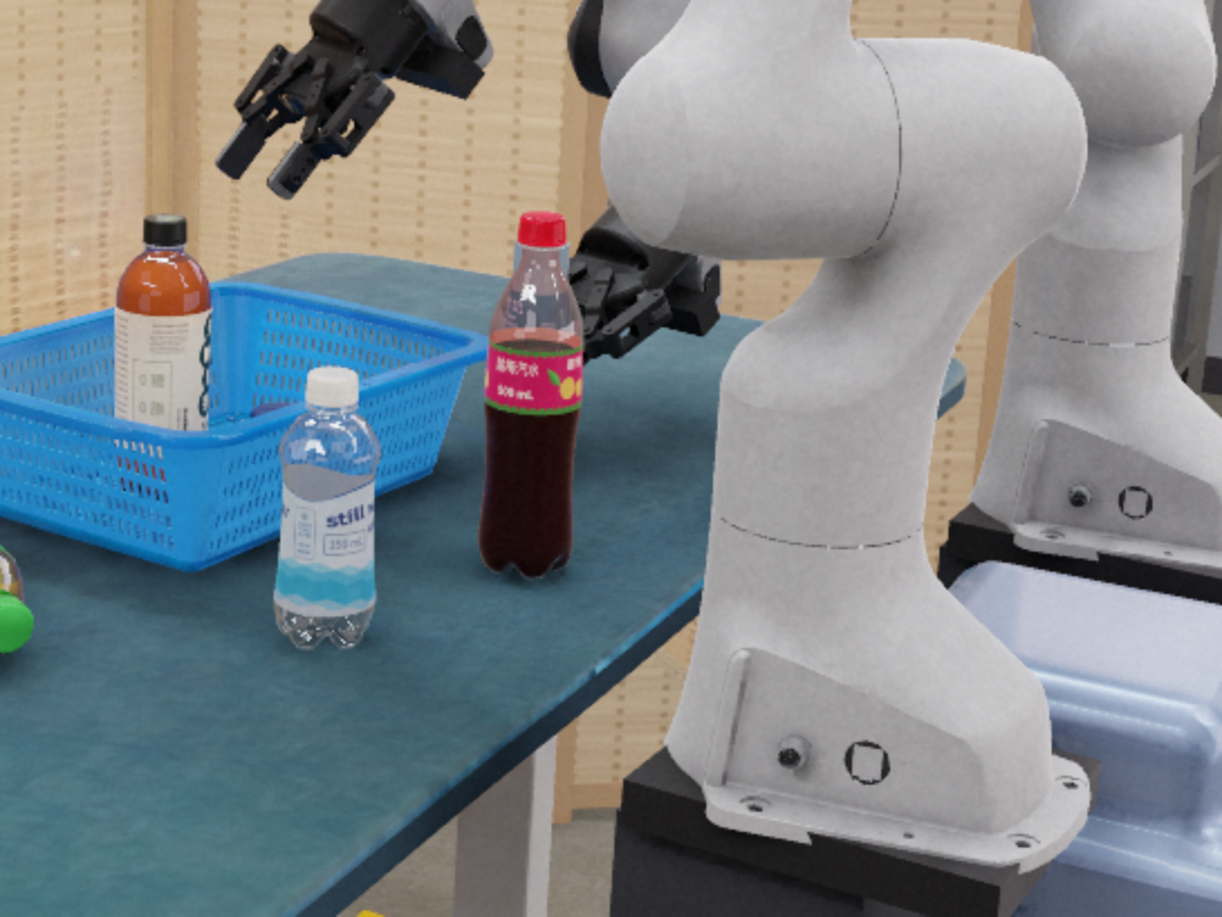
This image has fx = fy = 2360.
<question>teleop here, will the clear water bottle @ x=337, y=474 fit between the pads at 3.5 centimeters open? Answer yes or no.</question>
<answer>no</answer>
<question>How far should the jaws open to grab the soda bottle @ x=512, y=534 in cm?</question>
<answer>6 centimeters</answer>
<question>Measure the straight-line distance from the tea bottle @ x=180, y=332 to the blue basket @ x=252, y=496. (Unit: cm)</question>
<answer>14 centimeters</answer>
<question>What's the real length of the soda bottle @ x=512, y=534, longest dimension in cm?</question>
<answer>22 centimeters</answer>
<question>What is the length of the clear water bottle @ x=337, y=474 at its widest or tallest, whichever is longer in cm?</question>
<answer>14 centimeters</answer>
